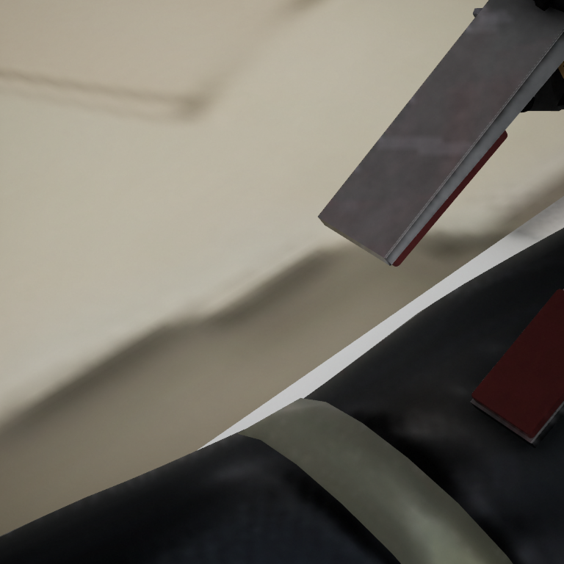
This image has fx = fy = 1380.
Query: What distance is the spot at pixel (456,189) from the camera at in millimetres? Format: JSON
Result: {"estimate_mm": 319}
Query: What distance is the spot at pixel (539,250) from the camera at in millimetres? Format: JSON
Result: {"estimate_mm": 482}
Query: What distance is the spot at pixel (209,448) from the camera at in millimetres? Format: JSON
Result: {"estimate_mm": 421}
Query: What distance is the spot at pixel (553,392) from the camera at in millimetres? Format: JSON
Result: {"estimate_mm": 388}
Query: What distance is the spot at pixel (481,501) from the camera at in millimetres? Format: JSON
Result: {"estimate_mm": 381}
